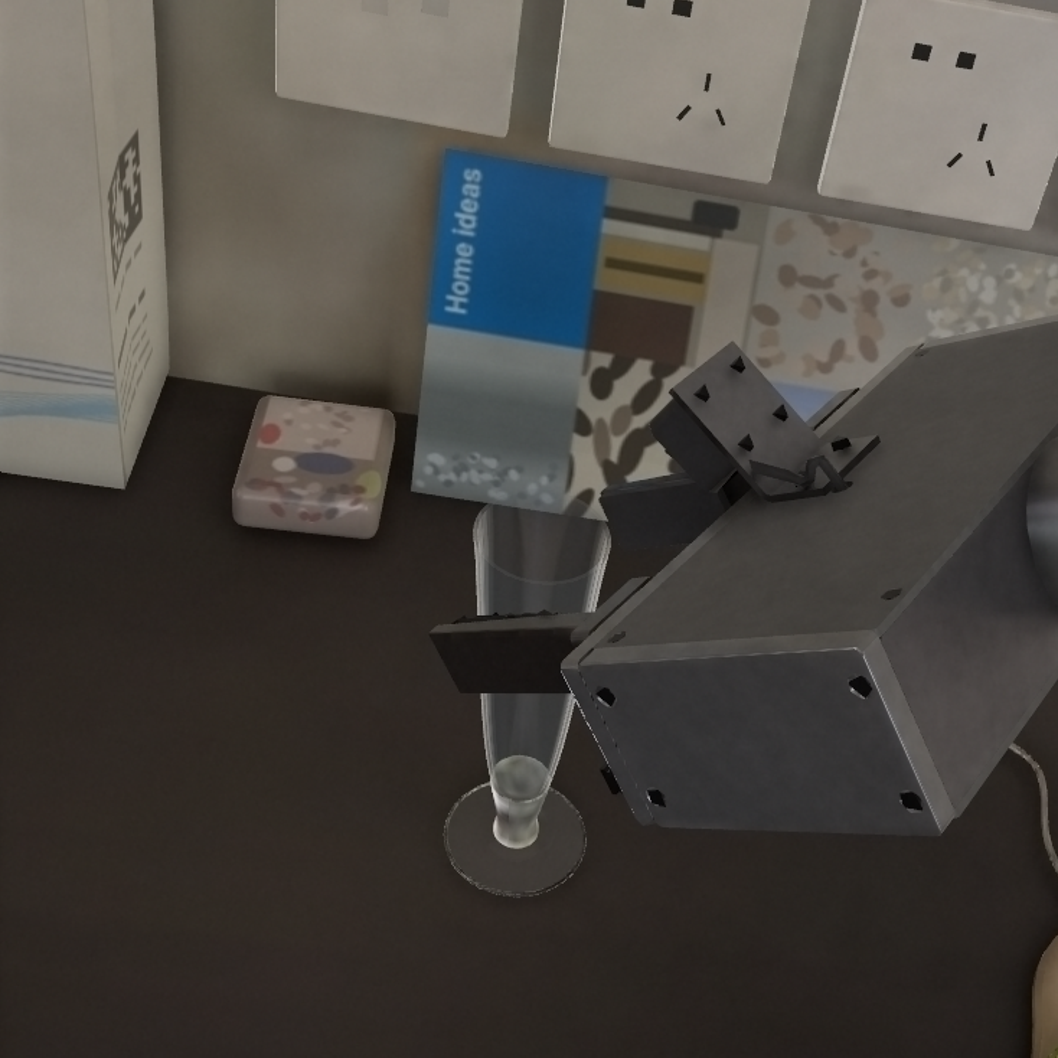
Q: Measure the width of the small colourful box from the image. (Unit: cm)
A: 5.4
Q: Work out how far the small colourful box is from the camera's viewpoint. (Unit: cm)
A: 63.3
